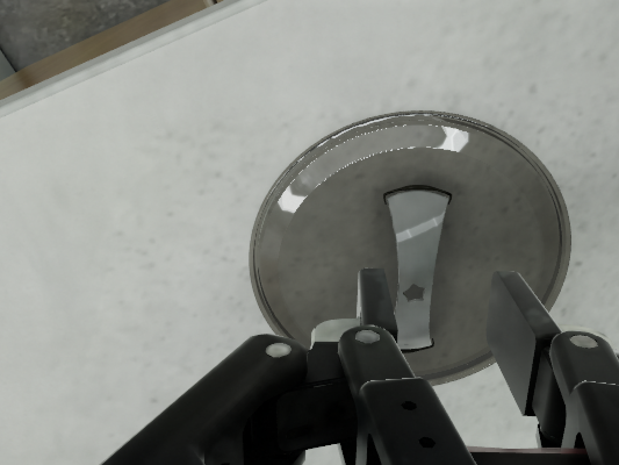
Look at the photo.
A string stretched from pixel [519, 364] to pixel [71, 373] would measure 0.18 m.
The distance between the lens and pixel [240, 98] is 0.20 m.
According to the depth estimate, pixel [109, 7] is 1.02 m from the camera.
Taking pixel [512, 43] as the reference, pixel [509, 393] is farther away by 0.06 m.
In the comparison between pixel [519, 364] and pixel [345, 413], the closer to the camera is pixel [345, 413].
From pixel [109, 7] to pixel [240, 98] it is 0.94 m.
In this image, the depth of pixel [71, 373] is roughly 0.25 m.
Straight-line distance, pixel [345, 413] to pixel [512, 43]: 0.12 m.
